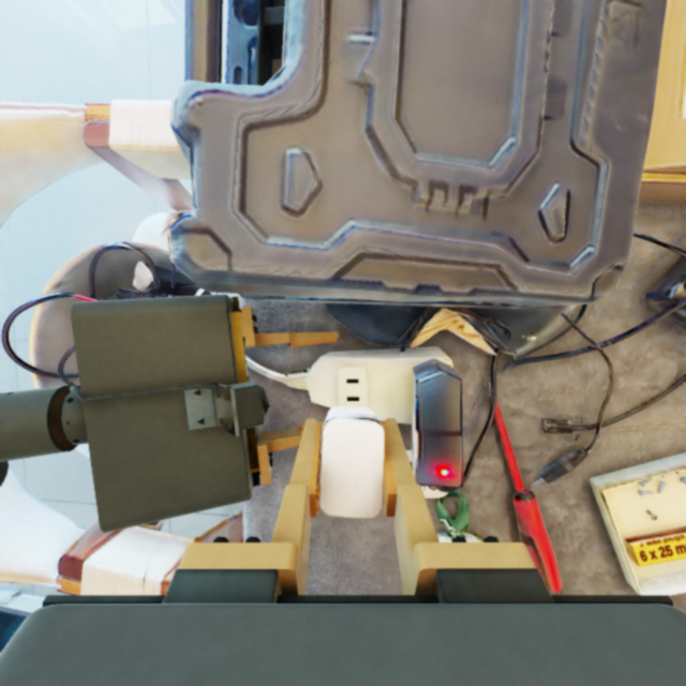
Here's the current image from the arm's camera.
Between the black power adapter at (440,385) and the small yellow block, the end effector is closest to the black power adapter.
